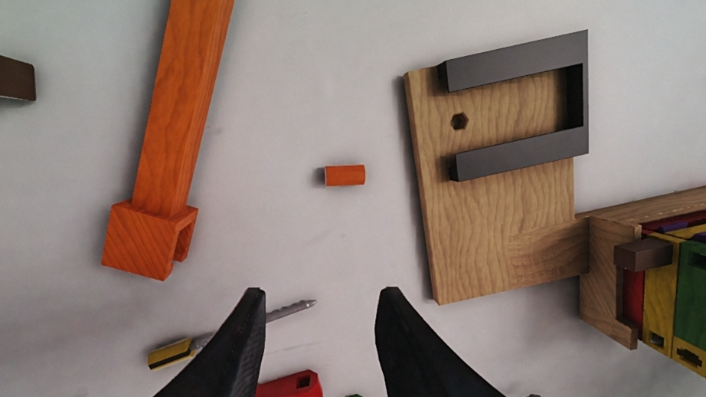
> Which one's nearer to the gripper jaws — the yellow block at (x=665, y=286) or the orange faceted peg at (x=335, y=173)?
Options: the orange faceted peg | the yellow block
the orange faceted peg
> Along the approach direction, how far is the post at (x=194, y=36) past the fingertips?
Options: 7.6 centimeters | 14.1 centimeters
7.6 centimeters
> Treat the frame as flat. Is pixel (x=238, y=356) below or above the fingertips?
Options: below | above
below
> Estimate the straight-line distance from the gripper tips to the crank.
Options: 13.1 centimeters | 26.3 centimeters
13.1 centimeters
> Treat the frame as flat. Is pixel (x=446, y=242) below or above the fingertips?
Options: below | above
above
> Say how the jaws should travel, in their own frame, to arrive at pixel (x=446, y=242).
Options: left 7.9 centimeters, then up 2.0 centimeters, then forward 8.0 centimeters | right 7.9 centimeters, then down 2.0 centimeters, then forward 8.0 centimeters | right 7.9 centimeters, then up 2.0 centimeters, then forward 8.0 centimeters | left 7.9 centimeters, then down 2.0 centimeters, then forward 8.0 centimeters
right 7.9 centimeters, then down 2.0 centimeters, then forward 8.0 centimeters
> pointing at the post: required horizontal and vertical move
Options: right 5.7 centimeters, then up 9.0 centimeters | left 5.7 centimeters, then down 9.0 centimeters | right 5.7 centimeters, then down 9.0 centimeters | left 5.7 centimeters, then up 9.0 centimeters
left 5.7 centimeters, then up 9.0 centimeters
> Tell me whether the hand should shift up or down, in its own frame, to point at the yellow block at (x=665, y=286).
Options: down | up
down
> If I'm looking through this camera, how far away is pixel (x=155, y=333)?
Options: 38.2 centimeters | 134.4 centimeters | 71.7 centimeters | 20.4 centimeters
20.4 centimeters
